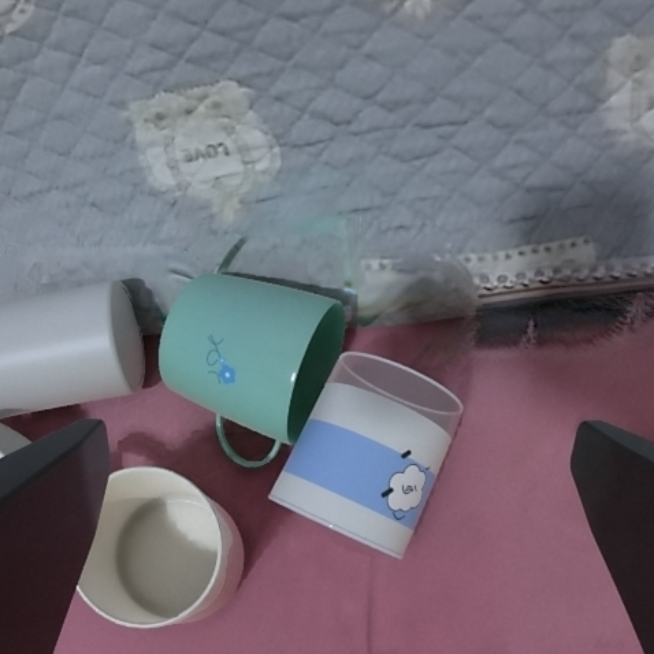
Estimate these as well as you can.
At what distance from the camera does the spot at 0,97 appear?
0.36 m
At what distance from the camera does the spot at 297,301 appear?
0.35 m
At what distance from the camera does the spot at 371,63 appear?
0.34 m
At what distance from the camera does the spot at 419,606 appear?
0.36 m
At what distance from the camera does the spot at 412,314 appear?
0.42 m
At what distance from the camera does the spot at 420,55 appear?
0.34 m
